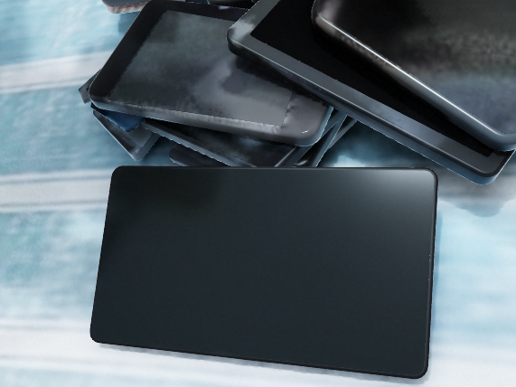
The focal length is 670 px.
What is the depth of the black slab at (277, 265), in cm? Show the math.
True size ≈ 12.9 cm
Opposite edges: (100, 256), (433, 274)
Size in the image = √((433 - 100)² + (274 - 256)²) = 333 px
Depth = focal length × true size / size in the image = 670 × 12.9 / 333 = 26.0 cm
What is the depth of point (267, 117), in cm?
26.6
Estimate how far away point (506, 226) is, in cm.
25.0
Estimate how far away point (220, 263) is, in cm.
25.9
